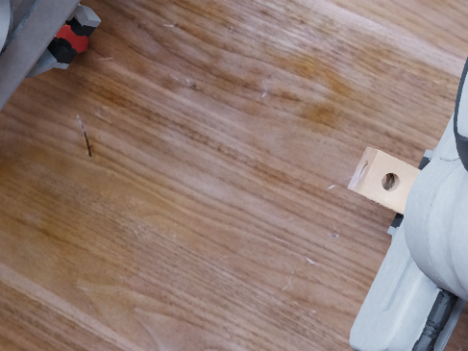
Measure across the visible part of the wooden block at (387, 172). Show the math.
True span: about 3.0 cm
Endpoints: (375, 201), (395, 157)
Span in the image = sqrt((395 - 375)^2 + (201 - 157)^2) = 48 px
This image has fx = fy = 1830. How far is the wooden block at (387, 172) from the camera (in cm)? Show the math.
Distance = focal length * true span / span in the image = 1830 * 3.0 / 48 = 114.4 cm
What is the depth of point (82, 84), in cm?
139.8
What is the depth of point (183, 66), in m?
1.352
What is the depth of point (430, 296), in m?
1.030
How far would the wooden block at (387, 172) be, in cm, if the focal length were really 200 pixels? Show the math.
Distance = focal length * true span / span in the image = 200 * 3.0 / 48 = 12.5 cm
